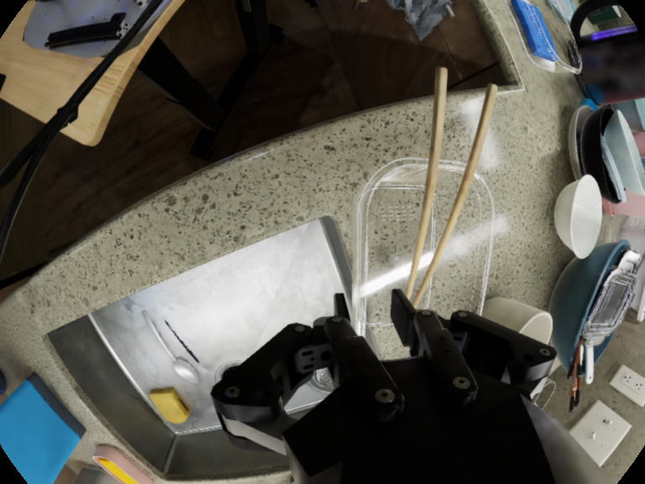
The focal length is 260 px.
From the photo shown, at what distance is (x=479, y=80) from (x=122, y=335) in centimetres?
86.3

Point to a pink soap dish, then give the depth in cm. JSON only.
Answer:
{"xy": [137, 474], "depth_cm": 28.8}

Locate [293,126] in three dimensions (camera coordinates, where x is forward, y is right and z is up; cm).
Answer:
(102.5, -12.1, 48.4)

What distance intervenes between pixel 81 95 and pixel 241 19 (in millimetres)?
849

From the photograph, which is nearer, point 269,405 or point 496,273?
point 269,405

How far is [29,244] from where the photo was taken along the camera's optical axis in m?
0.891

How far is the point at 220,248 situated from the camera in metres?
0.250

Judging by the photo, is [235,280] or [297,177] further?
[235,280]

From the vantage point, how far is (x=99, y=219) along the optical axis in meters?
0.964

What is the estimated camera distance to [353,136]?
0.247 m

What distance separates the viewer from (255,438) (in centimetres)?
6.7

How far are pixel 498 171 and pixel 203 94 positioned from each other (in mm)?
756

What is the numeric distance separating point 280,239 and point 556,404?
67.4 centimetres

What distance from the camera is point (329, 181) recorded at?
25.3cm

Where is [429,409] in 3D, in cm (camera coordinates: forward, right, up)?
(6.3, 3.2, -5.0)

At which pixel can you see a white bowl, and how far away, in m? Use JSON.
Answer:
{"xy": [582, 198], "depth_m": 0.280}

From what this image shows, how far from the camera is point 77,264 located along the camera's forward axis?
0.744 feet

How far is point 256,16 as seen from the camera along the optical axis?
0.588m

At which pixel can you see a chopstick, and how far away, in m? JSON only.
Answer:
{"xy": [475, 156], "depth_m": 0.169}
